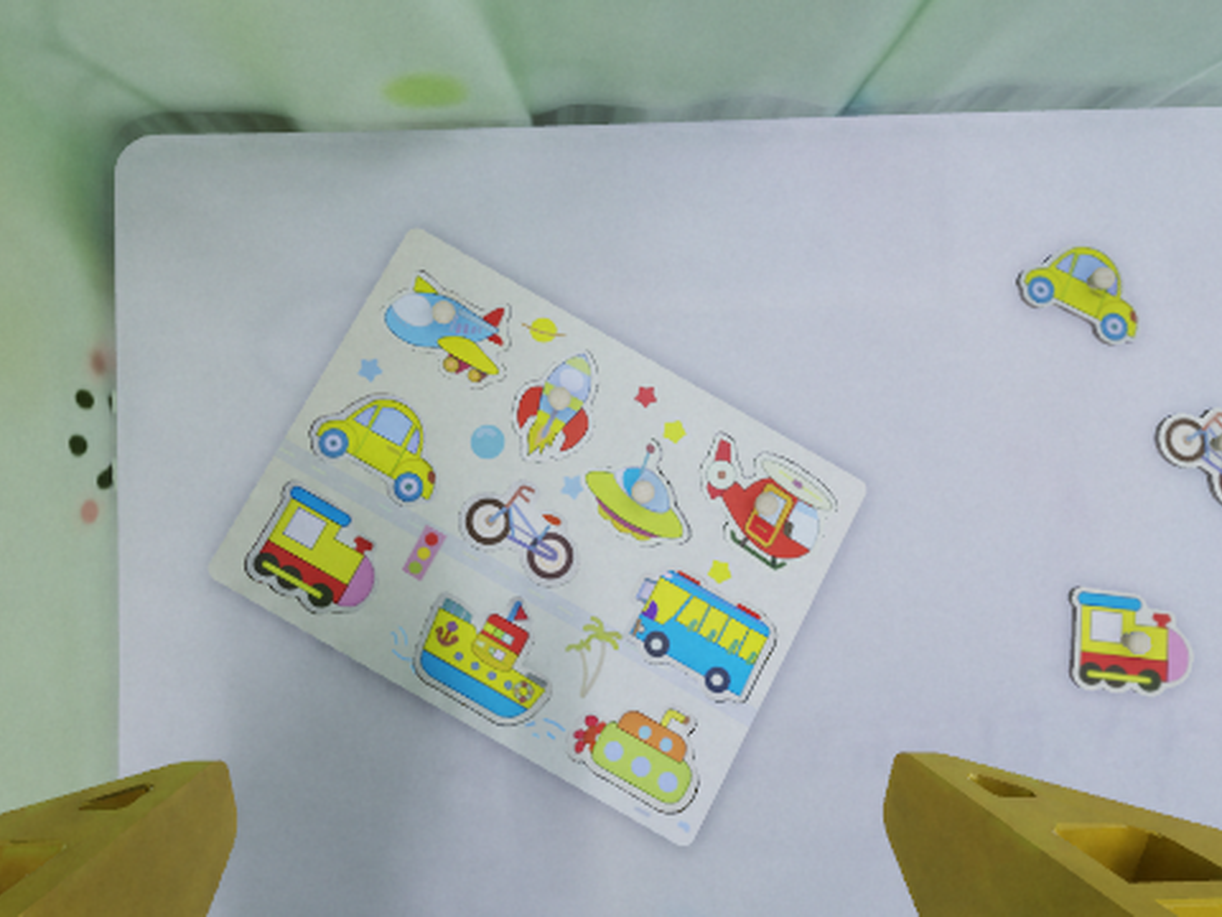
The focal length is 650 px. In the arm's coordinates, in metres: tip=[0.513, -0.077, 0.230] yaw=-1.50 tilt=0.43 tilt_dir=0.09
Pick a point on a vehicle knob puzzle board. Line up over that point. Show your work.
Vehicle knob puzzle board: at (520, 576)
Going straight down, the gripper lands at: (555, 583)
Gap right in the image ≈ -0.019 m
Gap up in the image ≈ 0.004 m
Image right, in the arm's axes = (cos(yaw), sin(yaw)) = (cos(-1.50), sin(-1.50)) = (0.071, -0.997)
Image up, in the arm's axes = (-sin(yaw), cos(yaw)) = (0.997, 0.071)
Move = gap right × image right + gap up × image up = -0.019 × (0.071, -0.997) + 0.004 × (0.997, 0.071) = (0.003, 0.019) m
Goal = tip + move = (0.513, -0.077) + (0.003, 0.019) = (0.516, -0.058) m
Length of the move = √(0.003² + 0.019²) = 0.019 m
Lined up before the move (within 0.02 m)? 0.019 < 0.02, so yes
